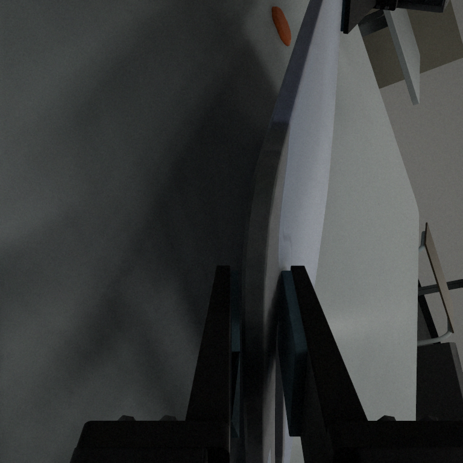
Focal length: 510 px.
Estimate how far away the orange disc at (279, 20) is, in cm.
54.7
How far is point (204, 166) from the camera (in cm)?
32.1
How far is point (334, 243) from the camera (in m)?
0.535
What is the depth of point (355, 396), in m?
0.106
